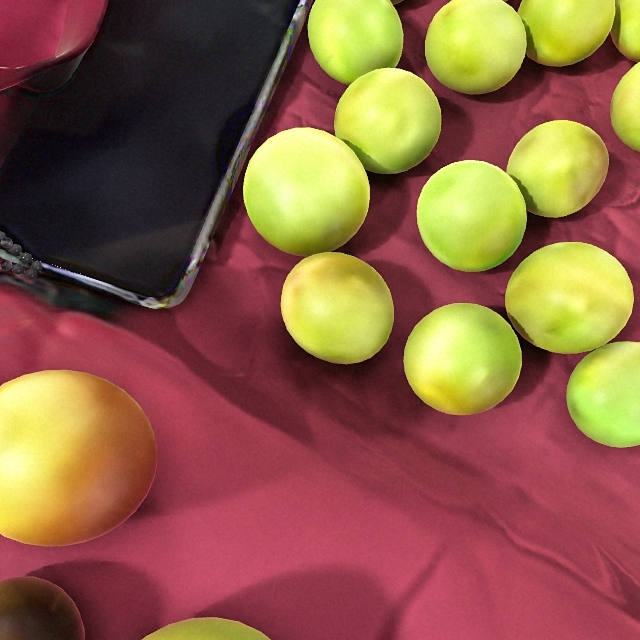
**Question:** Estimate the camera's range to the plum near (485, 208). Tell me briefly.
**Answer:** 164 millimeters from the camera.

**Question:** Checking: how far is the spot at (526, 559) from the plum near (485, 208)? Tell me briefly.
**Answer:** Looks like 94 millimeters.

**Question:** Could you tell me how far apart the spot at (234, 224) and the spot at (616, 391) really are? Tell me briefly.
**Answer:** Somewhere around 129 millimeters.

**Question:** What's the z-distance of the spot at (583, 510) from the camera? Tell me briefly.
**Answer:** Maybe 160 millimeters.

